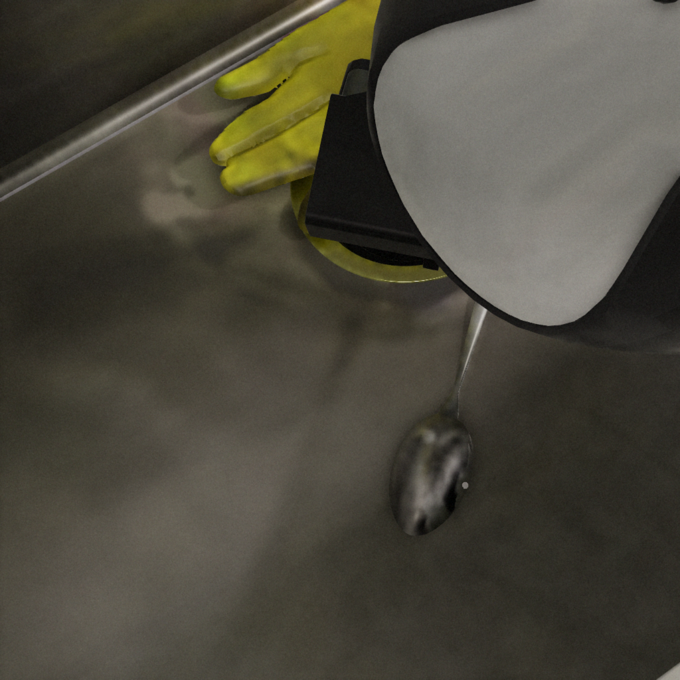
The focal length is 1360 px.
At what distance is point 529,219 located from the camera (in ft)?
0.785

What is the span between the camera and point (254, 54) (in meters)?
0.708

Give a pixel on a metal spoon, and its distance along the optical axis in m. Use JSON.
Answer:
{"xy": [435, 477], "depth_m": 0.591}

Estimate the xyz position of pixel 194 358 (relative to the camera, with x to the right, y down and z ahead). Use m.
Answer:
(-0.068, 0.009, 0.635)

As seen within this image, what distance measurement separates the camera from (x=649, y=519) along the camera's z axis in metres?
0.583

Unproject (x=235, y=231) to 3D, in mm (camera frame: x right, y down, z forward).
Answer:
(-51, -53, 667)

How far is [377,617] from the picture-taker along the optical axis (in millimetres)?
572

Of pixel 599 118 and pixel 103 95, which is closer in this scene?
pixel 599 118

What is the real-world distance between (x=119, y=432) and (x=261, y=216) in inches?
5.15

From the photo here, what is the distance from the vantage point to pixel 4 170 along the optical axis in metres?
0.675

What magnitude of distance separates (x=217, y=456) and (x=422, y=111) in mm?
382

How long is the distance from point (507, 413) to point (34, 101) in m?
0.270

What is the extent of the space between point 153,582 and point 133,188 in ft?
0.668

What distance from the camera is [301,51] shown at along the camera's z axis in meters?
0.691

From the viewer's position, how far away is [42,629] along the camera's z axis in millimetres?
577

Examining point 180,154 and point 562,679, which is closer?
point 562,679

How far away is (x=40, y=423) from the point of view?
623mm

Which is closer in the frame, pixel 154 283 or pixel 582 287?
pixel 582 287
